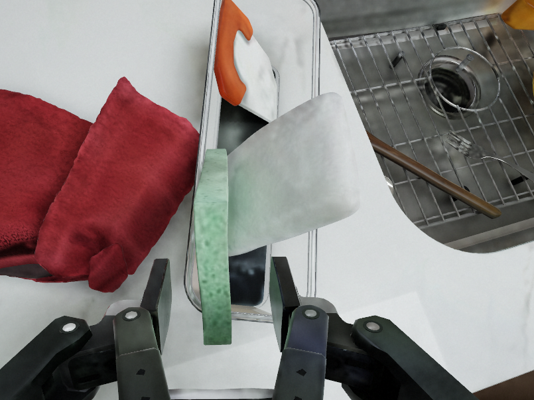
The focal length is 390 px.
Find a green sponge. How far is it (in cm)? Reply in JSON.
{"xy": [211, 304], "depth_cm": 16.9}
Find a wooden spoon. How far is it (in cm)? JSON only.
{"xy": [472, 201], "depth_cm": 54.6}
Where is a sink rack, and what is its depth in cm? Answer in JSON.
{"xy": [401, 56], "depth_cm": 61.8}
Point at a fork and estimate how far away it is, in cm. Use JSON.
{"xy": [475, 150], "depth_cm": 57.9}
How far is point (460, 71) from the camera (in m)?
0.661
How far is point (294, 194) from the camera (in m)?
0.202
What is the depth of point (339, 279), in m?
0.283
